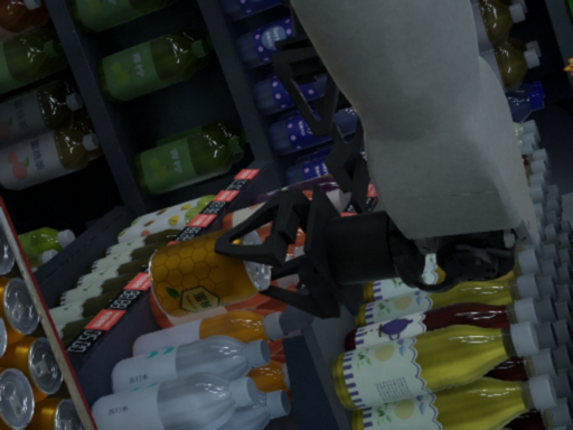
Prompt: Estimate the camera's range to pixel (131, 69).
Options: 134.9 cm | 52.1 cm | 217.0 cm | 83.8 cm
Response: 217.0 cm

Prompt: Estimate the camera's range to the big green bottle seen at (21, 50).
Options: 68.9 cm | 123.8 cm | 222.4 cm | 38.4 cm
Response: 222.4 cm

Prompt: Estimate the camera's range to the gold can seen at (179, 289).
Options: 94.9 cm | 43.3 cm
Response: 94.9 cm

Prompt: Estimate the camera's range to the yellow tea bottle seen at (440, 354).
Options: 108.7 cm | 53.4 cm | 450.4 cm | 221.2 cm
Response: 108.7 cm

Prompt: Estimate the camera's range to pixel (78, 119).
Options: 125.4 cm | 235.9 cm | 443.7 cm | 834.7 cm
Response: 235.9 cm

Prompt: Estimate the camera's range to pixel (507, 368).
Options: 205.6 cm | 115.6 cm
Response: 115.6 cm

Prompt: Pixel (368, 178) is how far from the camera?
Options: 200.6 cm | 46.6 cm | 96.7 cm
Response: 96.7 cm

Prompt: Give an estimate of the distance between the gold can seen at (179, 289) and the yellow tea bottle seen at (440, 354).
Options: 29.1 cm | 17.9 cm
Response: 29.1 cm

